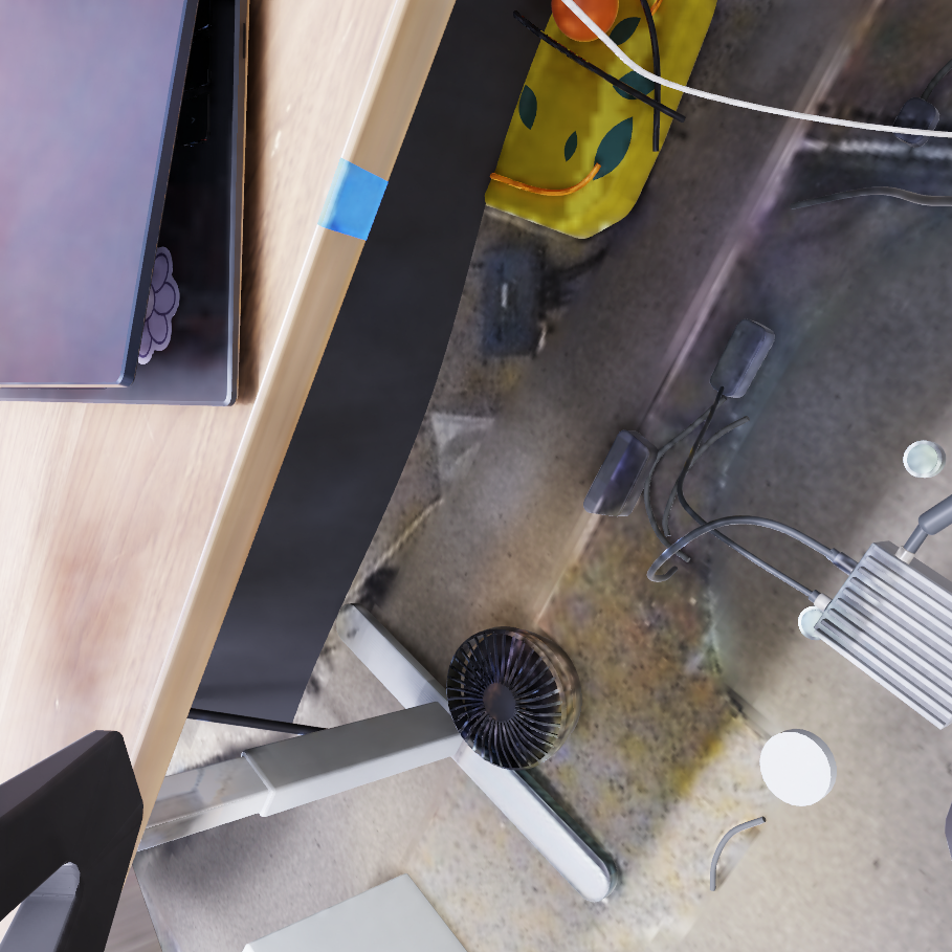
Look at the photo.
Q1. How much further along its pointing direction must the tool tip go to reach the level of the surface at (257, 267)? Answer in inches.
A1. Roughly 9.2 in ahead of the tips.

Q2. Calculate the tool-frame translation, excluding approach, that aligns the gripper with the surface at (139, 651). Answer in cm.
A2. You'd move 16.7 cm left and 15.1 cm down.

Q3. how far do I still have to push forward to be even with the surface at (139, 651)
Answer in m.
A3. Looks like 0.211 m.

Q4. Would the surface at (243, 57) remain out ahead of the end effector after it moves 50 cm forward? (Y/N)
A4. N

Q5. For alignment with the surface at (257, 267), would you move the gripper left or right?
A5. I'm going with left.

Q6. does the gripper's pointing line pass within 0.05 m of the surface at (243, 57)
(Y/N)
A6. N

